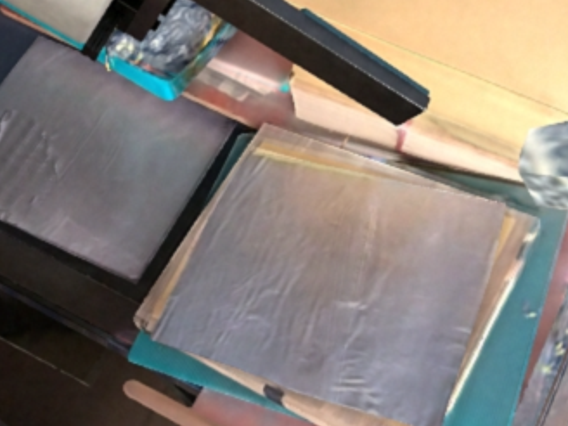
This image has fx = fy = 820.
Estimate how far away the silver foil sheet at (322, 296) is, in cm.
71.2
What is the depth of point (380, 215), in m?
0.688
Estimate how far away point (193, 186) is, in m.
0.786
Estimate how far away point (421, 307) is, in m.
0.633
